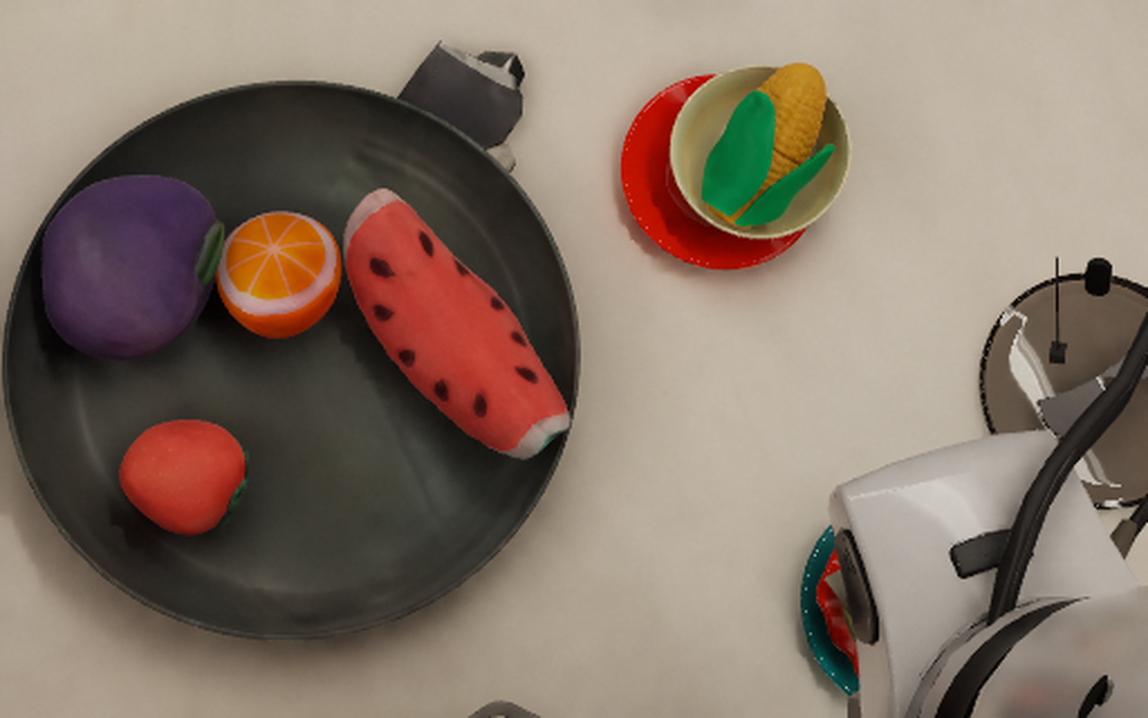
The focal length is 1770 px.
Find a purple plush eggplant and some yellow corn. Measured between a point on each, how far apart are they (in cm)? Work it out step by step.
Purple plush eggplant: at (97, 279), depth ≈ 73.7 cm
Yellow corn: at (790, 120), depth ≈ 78.9 cm
Offset in the image plane ≈ 30.4 cm
Depth offset = 78.9 − 73.7 = 5.2 cm
Distance = √(offset in the image plane² + depth offset²) = √(30.4² + 5.2²) = 30.8 cm
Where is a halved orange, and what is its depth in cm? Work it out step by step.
Location: (274, 286)
Edges: (235, 316), (325, 226)
Size in the image = √((325 − 235)² + (316 − 226)²) = 127 px
True size ≈ 5.7 cm
Distance from the camera = focal length × true size ÷ size in the image = 1770 × 5.7 ÷ 127 = 79.4 cm
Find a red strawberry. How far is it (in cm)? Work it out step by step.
Location: (182, 465)
Edges: (130, 446), (239, 501)
Size in the image = √((239 − 130)² + (501 − 446)²) = 122 px
True size ≈ 5.1 cm
Distance from the camera = focal length × true size ÷ size in the image = 1770 × 5.1 ÷ 122 = 74.0 cm
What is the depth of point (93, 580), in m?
0.779
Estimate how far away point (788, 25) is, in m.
0.862
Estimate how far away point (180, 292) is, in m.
0.747
